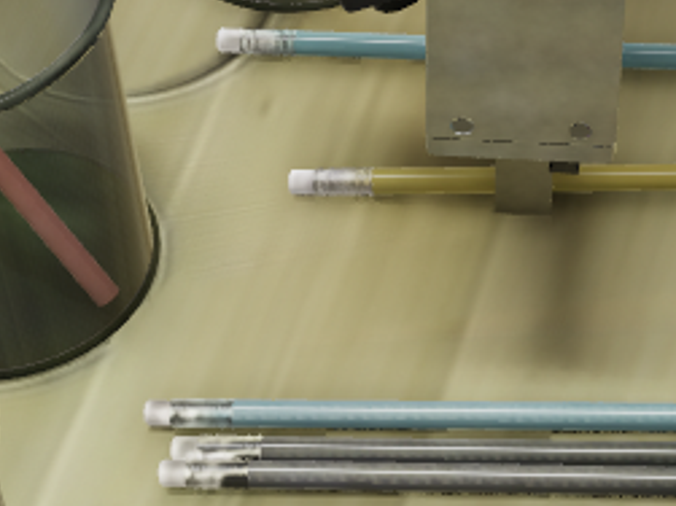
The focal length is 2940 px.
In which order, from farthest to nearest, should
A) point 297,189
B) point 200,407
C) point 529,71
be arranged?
point 297,189 → point 200,407 → point 529,71

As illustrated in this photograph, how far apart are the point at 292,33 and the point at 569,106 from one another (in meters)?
0.185

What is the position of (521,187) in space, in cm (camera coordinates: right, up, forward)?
(4.8, 1.7, 77.8)

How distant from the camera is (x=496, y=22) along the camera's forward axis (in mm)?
648

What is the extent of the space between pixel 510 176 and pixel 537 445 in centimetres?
8.5

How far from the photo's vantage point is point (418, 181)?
792mm

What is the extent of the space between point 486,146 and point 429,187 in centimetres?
11.6

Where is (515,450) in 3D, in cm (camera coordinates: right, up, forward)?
(4.4, -4.9, 72.3)

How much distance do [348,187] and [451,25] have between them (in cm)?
15.0

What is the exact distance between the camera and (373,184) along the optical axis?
794 millimetres

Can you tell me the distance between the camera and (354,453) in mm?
729

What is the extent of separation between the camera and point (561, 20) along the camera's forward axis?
25.43 inches

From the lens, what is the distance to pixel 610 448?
72.0cm

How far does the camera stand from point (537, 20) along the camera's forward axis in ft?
2.121

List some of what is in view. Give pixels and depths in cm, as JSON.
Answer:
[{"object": "yellow pencil", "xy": [591, 178], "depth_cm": 78.5}, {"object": "blue pencil", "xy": [513, 421], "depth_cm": 73.2}]

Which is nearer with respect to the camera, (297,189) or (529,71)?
(529,71)

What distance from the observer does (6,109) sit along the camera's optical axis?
27.37 inches
